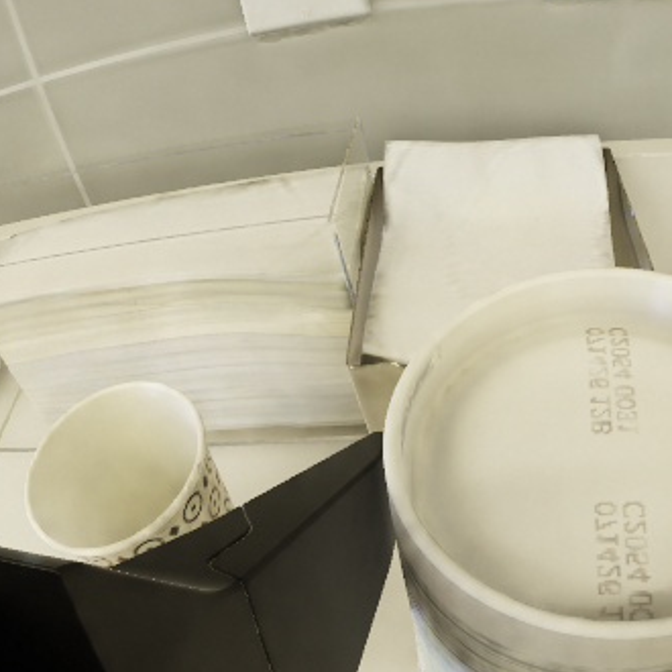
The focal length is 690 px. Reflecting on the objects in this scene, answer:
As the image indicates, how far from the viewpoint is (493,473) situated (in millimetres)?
89

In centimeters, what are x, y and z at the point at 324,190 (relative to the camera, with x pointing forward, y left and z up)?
(37.6, 0.8, 8.0)

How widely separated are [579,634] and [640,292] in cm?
5.7

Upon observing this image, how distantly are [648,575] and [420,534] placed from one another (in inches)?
1.11

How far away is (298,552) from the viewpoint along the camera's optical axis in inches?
2.91

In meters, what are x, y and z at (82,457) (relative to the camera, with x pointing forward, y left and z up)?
(0.315, 0.124, -0.056)

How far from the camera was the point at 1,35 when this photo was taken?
1.261 ft

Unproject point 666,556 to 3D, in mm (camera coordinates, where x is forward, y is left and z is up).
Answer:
(74, -39, -27)

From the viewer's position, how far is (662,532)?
76 mm

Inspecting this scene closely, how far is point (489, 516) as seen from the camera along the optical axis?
3.34 inches

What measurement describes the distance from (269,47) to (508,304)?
1.066ft

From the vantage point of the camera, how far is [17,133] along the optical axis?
17.12 inches

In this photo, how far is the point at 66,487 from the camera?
0.305 m

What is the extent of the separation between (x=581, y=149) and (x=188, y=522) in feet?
0.909

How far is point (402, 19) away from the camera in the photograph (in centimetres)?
35.4

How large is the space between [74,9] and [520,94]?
0.276 metres

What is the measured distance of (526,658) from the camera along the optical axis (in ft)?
0.233

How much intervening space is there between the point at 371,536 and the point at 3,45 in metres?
0.428
